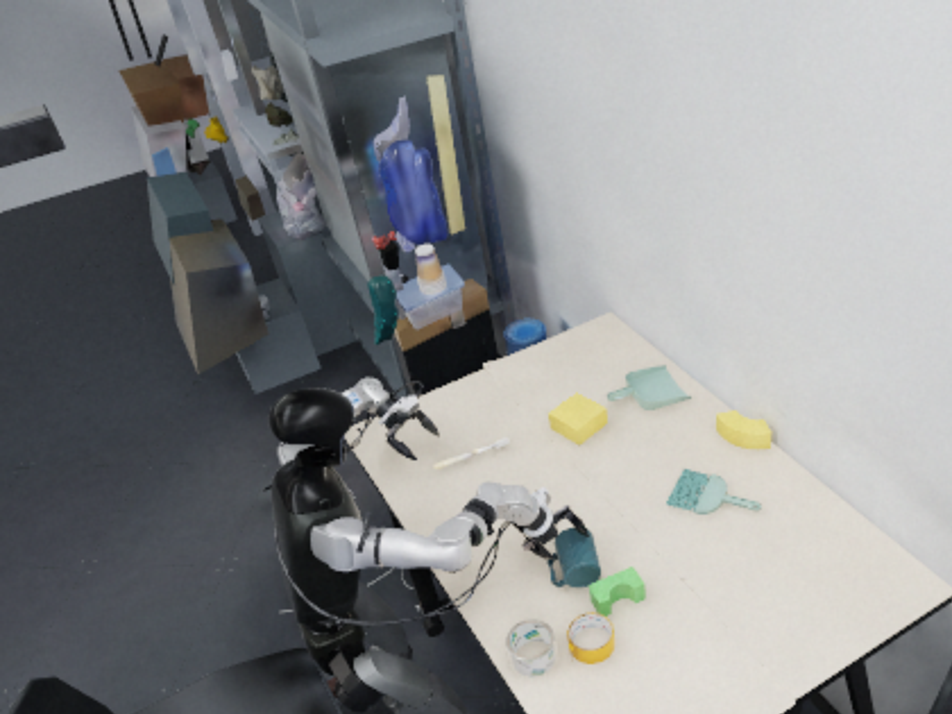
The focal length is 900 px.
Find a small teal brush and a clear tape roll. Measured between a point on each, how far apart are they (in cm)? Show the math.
Small teal brush: at (685, 495), depth ~ 195.2 cm
Clear tape roll: at (538, 669), depth ~ 163.4 cm
Gap in the image plane ~ 42.6 cm
Depth gap = 195.2 - 163.4 = 31.8 cm
Total distance = sqrt(gap in the image plane**2 + depth gap**2) = sqrt(42.6**2 + 31.8**2) = 53.2 cm
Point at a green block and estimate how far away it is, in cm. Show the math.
Location: (629, 588)
Edge pixels: (591, 602), (643, 580)
Span in pixels = sqrt((643 - 591)**2 + (602 - 580)**2) = 56 px
Real span ~ 10.9 cm
Distance = focal length * real span / span in pixels = 900 * 10.9 / 56 = 175.2 cm
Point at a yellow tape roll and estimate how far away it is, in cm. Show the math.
Location: (595, 619)
Edge pixels: (590, 612), (590, 664)
Span in pixels = 664 - 612 = 52 px
Real span ~ 10.0 cm
Distance = focal length * real span / span in pixels = 900 * 10.0 / 52 = 173.1 cm
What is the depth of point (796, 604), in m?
1.723
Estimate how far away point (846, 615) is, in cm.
169.4
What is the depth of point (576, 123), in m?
2.235
